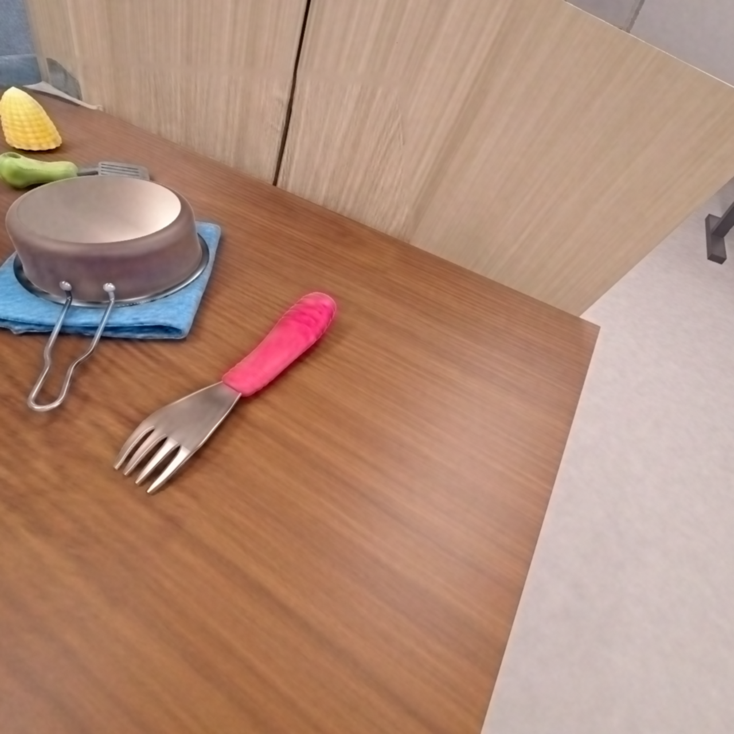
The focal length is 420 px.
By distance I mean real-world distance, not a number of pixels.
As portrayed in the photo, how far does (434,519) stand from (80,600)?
0.401 ft

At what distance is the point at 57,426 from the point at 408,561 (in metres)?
0.150

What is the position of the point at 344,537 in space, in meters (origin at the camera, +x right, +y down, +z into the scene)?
(-0.008, 0.064, 0.156)

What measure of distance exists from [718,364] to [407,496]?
183.3 cm

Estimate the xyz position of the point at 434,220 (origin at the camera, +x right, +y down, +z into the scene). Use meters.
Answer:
(0.049, -0.105, 0.299)

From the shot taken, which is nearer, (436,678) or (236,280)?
(436,678)

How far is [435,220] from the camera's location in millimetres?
299

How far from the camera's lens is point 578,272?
0.268 meters

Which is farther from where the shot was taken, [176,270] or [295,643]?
[176,270]

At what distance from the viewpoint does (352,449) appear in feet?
0.601

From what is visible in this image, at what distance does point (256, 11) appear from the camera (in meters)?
0.282

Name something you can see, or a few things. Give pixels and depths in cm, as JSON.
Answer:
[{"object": "blue cloth", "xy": [165, 315], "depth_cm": 20.9}, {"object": "red handled fork", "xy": [291, 339], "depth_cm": 21.0}, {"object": "metal pot", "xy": [116, 253], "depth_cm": 19.9}]

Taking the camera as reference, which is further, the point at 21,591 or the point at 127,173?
the point at 127,173

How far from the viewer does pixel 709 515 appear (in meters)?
1.044

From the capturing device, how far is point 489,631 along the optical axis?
141 mm

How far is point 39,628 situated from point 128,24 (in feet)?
1.414

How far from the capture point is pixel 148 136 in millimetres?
390

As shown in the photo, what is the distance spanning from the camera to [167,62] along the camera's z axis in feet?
1.126
